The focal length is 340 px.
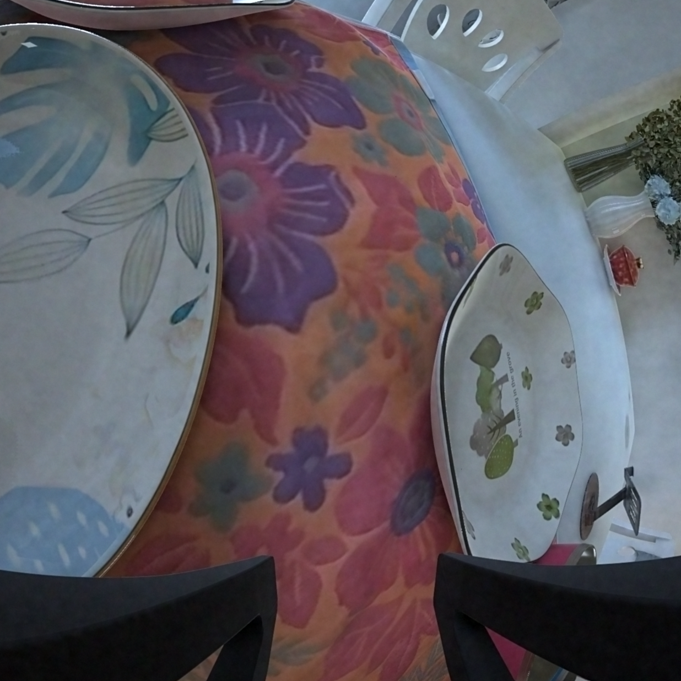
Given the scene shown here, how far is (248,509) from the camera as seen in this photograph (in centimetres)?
10.9

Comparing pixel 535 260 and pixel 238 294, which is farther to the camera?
pixel 535 260

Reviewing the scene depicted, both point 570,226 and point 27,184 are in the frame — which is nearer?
point 27,184

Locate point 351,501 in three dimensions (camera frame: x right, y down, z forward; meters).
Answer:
(0.004, 0.068, 0.133)

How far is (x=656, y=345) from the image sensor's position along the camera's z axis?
2.081 feet

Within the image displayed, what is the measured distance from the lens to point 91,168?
0.286 feet

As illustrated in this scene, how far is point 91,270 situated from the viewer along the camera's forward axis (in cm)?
8.7

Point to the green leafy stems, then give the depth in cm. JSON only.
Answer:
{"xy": [664, 145], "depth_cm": 40.0}

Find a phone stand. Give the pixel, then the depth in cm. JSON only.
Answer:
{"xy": [590, 500], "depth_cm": 34.7}

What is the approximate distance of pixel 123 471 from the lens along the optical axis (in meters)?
0.073

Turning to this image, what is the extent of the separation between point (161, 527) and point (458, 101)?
431 millimetres

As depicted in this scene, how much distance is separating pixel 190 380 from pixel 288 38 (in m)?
0.215

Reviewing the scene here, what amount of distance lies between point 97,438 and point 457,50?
601mm

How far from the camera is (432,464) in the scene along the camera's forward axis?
0.166 metres

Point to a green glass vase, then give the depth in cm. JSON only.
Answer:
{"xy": [604, 161], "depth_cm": 52.1}

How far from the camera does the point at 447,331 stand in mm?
130

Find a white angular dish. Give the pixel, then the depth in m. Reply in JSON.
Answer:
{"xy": [490, 366], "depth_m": 0.202}

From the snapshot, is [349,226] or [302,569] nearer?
[302,569]

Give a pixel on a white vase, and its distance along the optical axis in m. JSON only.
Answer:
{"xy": [609, 212], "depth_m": 0.539}

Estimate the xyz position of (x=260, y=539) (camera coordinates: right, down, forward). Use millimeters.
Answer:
(-30, 73, 109)

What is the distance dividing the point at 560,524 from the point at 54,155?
483 mm

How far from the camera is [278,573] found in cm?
10.9
